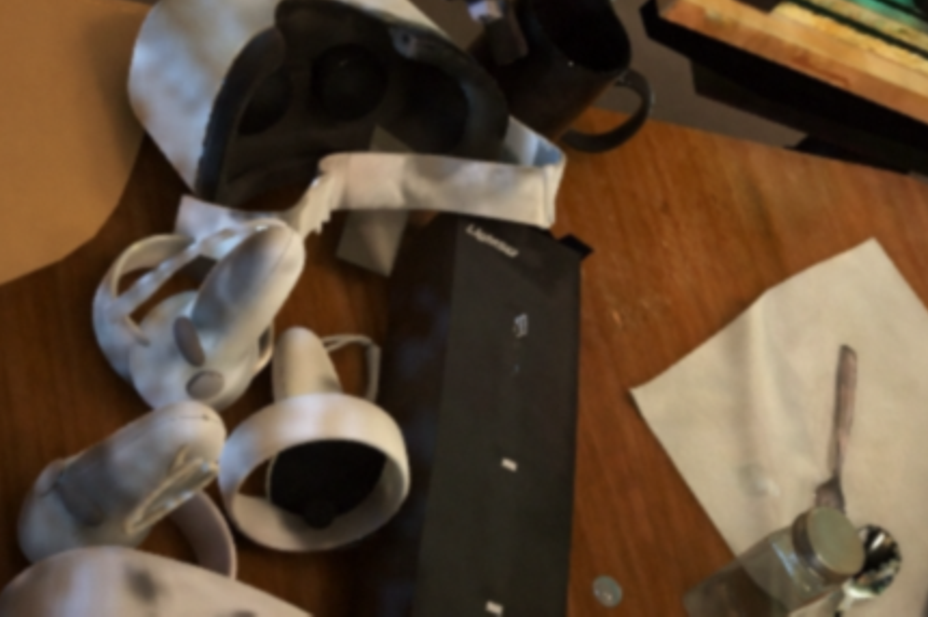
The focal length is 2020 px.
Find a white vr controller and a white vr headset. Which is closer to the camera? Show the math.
White vr controller: at (229, 324), depth ≈ 96.1 cm
White vr headset: at (367, 128), depth ≈ 118.7 cm
Comparison: 96.1 < 118.7
Closer to the camera: white vr controller
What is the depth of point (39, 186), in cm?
103.8
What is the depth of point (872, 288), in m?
1.463
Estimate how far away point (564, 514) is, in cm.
104.6
